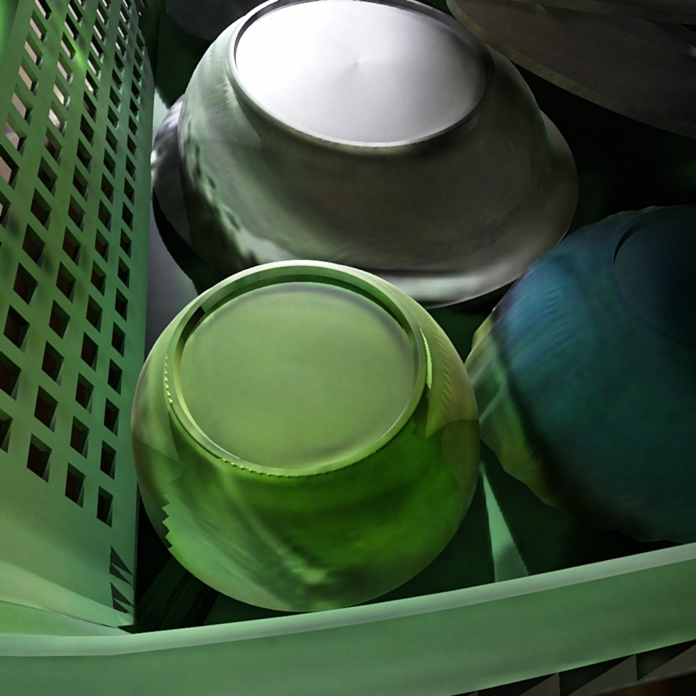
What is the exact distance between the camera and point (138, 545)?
0.152m

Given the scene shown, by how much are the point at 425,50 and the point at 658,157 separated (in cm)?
10.2

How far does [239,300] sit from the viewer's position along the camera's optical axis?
14.5 centimetres

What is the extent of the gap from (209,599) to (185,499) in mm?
33

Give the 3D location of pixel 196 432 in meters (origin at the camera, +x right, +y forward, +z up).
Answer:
(-0.029, 0.123, -0.016)

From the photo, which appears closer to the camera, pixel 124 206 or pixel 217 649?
pixel 217 649

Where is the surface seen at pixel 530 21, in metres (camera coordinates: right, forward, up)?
(0.061, 0.216, 0.109)

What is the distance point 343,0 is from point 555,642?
0.230 meters

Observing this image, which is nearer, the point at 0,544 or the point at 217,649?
the point at 217,649

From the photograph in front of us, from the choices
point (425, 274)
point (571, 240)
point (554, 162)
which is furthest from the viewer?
point (554, 162)

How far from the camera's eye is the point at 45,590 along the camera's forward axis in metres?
0.110

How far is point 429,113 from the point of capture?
19.6cm

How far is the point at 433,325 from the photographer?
5.75 inches

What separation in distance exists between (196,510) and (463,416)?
0.058 m

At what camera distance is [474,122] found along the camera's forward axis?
0.634ft

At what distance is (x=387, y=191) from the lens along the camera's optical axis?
0.602 feet

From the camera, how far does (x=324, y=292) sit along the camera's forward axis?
14.6cm
